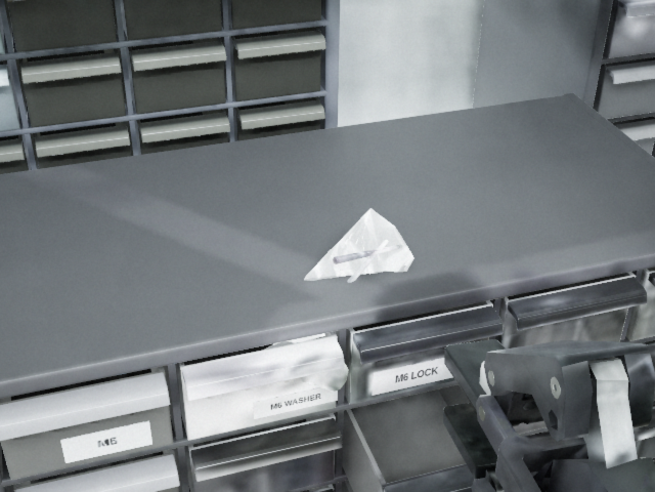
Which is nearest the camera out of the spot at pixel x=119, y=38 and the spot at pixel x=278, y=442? spot at pixel x=278, y=442
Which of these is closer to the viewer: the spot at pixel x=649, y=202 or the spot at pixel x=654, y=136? spot at pixel x=649, y=202
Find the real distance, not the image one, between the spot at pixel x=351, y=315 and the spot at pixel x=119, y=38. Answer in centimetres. 23.3
